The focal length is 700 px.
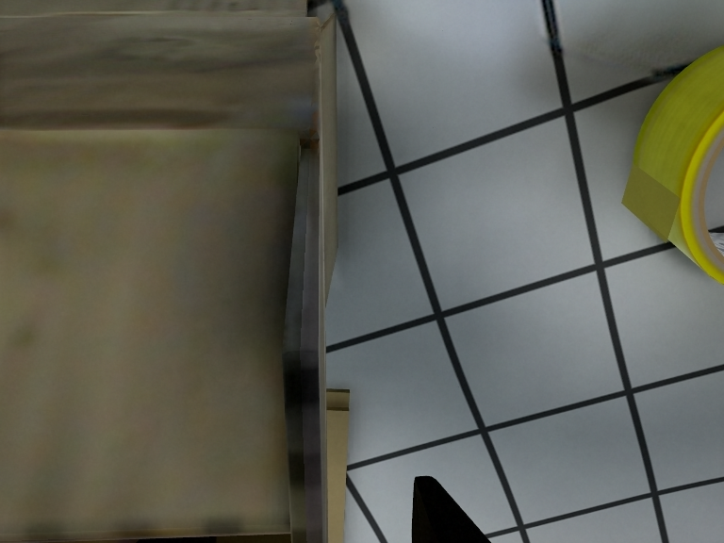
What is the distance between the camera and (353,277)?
1.035 ft

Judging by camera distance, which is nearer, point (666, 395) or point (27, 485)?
point (27, 485)

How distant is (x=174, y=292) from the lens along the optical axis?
76mm

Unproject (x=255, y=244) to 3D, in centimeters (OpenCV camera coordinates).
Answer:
(-1.2, -0.3, 8.1)

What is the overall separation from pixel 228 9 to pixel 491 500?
0.922ft

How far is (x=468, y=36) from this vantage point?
0.273 metres

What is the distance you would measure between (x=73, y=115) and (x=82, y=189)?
19 mm

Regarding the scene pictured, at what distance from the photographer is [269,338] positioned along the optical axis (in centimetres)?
7.3

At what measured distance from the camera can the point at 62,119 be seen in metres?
0.096

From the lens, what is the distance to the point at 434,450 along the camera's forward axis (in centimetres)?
36.1

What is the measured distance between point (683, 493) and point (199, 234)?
0.380 m

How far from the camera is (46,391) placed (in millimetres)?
69

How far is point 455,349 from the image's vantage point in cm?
33.5

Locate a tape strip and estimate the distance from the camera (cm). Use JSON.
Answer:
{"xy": [652, 195], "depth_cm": 27.9}

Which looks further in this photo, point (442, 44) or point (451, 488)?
point (451, 488)

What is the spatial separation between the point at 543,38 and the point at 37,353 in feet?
0.817

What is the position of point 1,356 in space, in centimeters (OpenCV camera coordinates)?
(-3.6, 0.9, 7.1)

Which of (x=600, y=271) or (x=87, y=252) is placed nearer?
(x=87, y=252)
